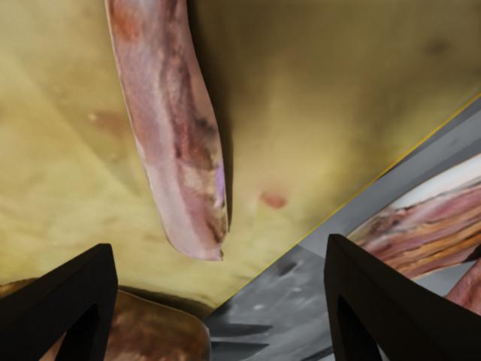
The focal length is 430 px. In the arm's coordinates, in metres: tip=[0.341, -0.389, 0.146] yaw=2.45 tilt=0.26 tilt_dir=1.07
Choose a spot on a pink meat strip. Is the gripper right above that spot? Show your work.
Pink meat strip: at (152, 31)
Where the gripper would land: (216, 98)
Offset right in the picture ≈ -0.018 m
Offset up in the picture ≈ 0.031 m
Picture right, in the arm's axes = (cos(yaw), sin(yaw)) = (cos(2.45), sin(2.45)) = (-0.770, 0.638)
Picture up, in the arm's axes = (-sin(yaw), cos(yaw)) = (-0.638, -0.770)
Move = offset right × picture right + offset up × picture up = -0.018 × (-0.770, 0.638) + 0.031 × (-0.638, -0.770) = (-0.006, -0.035) m
New position = tip + move = (0.341, -0.389) + (-0.006, -0.035) = (0.335, -0.424) m
Length of the move = √((-0.006)² + (-0.035)²) = 0.036 m
Lined up (within 0.02 m)? 0.036 ≥ 0.02, so no
